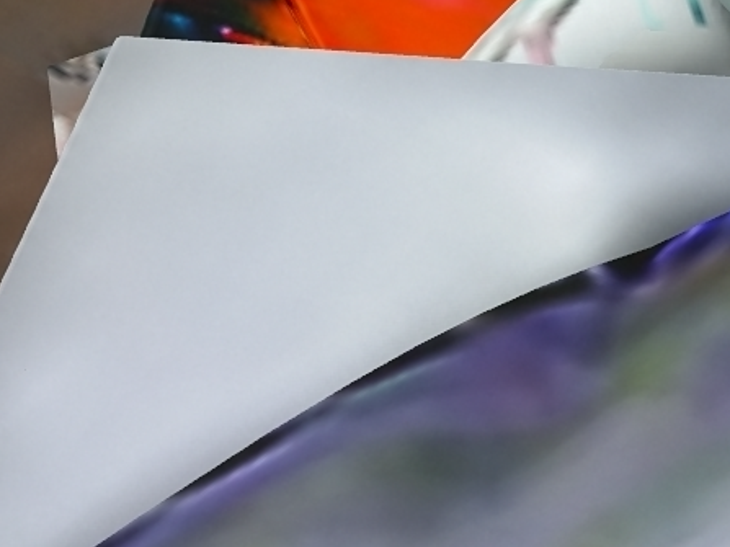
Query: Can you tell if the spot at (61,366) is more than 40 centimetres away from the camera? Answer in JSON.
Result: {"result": true}
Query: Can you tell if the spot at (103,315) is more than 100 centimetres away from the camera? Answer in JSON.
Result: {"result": false}
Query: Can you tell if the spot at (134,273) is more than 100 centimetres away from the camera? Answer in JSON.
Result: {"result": false}
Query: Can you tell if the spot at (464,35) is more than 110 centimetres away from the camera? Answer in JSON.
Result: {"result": false}
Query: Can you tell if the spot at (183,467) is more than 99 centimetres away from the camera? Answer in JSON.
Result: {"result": false}
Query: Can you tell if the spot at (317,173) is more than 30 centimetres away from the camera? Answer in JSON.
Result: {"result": true}
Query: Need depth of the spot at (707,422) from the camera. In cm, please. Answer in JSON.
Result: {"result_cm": 56.4}
